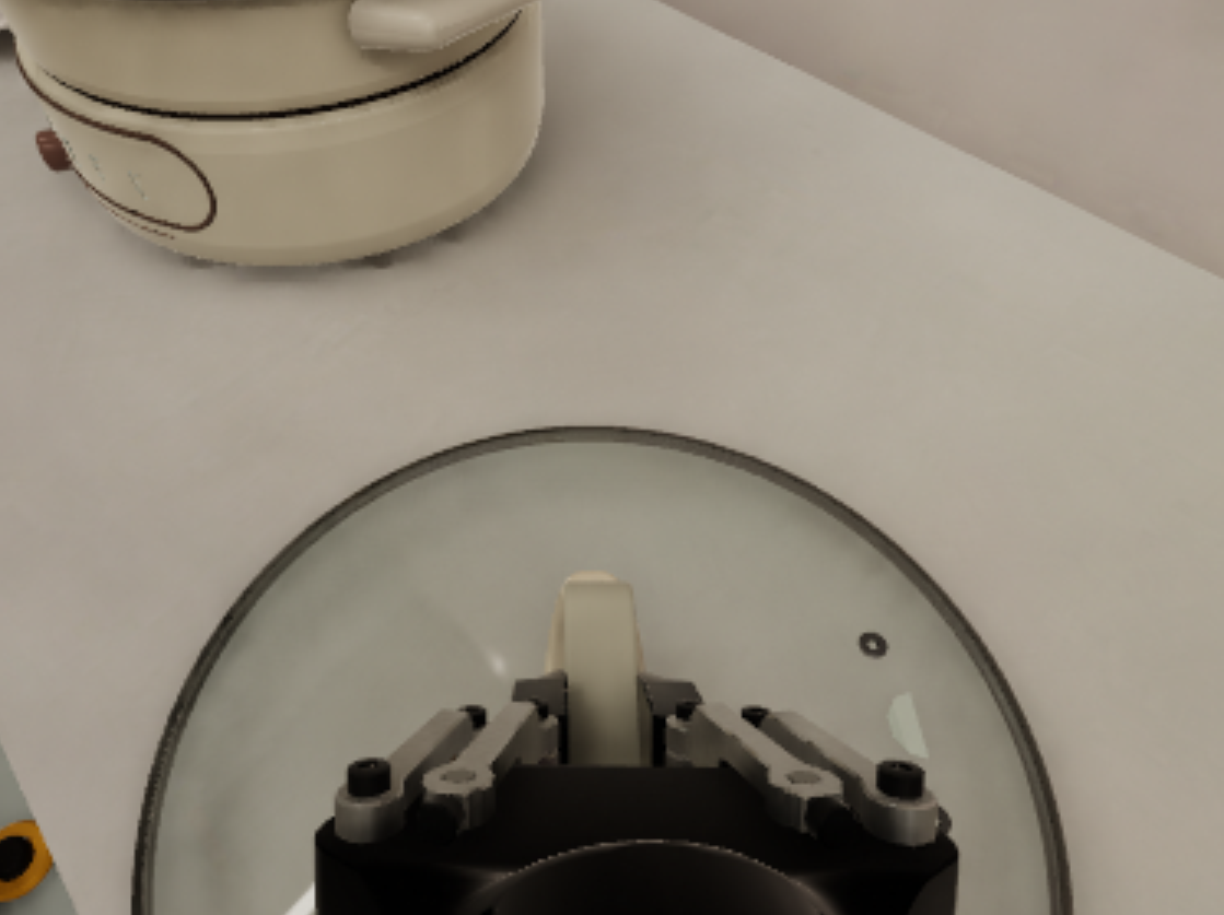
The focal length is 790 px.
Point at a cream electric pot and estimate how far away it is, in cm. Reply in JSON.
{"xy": [178, 100], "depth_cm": 35.2}
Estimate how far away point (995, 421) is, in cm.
37.1
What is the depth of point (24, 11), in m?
0.345
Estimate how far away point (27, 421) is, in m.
0.373
